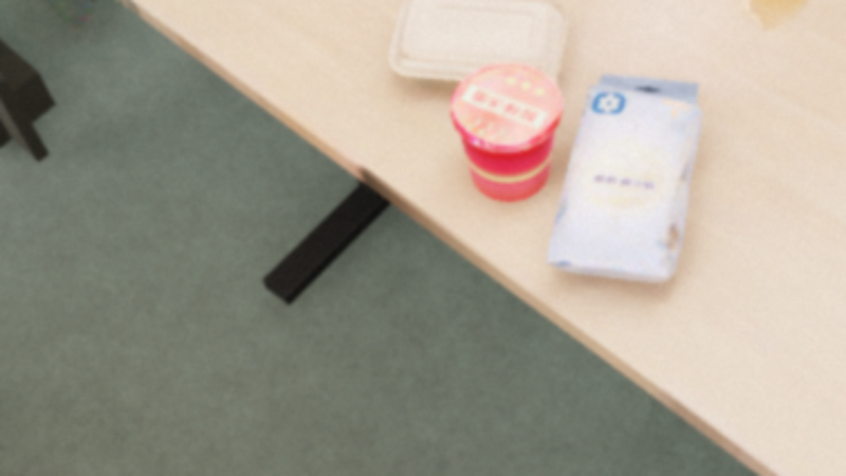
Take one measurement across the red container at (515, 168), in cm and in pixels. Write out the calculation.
Actual size ~ 8.0 cm
Edges: (469, 172), (549, 166)
Apparent size = sqrt((549 - 469)**2 + (172 - 166)**2) = 80 px
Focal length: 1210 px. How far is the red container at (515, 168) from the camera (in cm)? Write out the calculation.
Depth = focal length * actual size / apparent size = 1210 * 8.0 / 80 = 121.0 cm
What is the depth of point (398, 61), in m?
1.29
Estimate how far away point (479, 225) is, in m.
1.21
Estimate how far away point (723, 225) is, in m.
1.19
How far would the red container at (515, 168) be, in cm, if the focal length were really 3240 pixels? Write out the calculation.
Depth = focal length * actual size / apparent size = 3240 * 8.0 / 80 = 324.0 cm
